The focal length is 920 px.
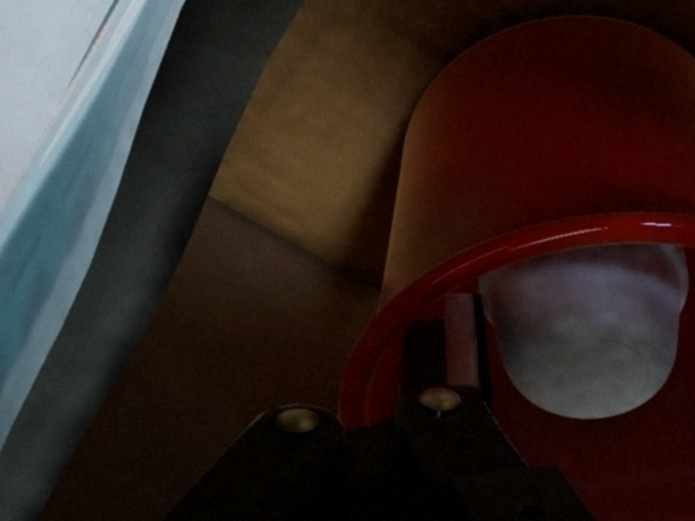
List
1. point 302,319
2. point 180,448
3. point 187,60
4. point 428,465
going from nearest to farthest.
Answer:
point 187,60 < point 428,465 < point 180,448 < point 302,319

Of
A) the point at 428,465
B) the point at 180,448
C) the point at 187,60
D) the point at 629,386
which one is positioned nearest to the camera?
the point at 187,60

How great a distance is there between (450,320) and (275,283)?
0.084 meters

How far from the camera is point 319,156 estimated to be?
220 mm

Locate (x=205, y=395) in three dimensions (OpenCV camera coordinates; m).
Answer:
(-0.029, 0.027, 0.193)

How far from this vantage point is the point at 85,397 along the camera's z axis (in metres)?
0.032

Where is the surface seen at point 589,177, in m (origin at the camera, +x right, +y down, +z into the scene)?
(0.037, -0.013, 0.139)

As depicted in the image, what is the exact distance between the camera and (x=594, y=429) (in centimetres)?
19.8

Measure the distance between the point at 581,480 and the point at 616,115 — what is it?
0.261 ft

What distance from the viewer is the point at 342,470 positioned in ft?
0.385

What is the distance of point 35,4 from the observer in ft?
0.668

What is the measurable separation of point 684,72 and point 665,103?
20 millimetres

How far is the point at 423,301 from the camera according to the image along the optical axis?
0.447 ft

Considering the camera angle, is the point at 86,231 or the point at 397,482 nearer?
the point at 86,231

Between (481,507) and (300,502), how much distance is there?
0.022m

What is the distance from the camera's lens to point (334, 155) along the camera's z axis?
21.9 centimetres

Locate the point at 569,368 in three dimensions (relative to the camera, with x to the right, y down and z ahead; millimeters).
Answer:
(37, 18, 152)

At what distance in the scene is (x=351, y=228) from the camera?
23.5 cm

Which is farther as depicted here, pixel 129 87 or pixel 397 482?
pixel 397 482

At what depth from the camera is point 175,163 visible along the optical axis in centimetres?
2.5
